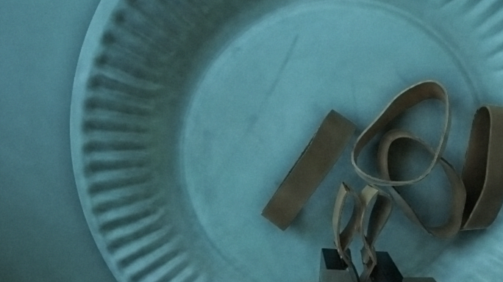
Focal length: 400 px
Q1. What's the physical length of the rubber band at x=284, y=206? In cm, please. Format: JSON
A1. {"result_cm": 5.5}

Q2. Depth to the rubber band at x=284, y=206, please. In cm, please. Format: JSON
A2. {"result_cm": 17.2}

